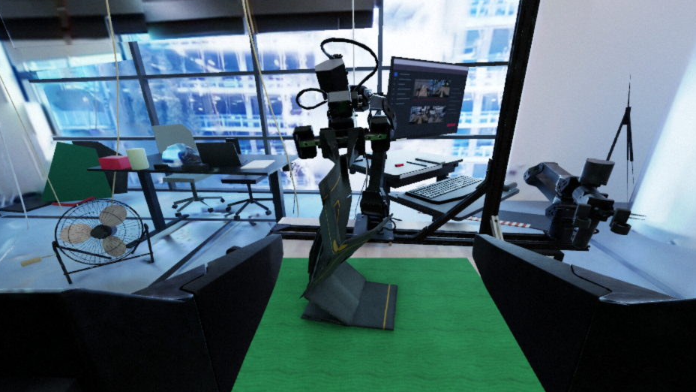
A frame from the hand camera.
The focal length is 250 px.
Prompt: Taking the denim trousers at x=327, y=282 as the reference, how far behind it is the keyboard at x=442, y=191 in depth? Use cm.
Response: 66.8

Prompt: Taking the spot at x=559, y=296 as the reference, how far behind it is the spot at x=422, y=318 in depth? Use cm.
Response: 37.7

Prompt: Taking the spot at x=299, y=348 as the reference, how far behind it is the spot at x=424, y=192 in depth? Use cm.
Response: 72.8

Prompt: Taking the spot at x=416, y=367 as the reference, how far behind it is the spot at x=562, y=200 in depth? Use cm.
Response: 40.9

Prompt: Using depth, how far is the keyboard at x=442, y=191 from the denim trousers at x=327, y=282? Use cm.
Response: 82.7

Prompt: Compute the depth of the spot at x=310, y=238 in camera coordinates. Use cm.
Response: 89.8

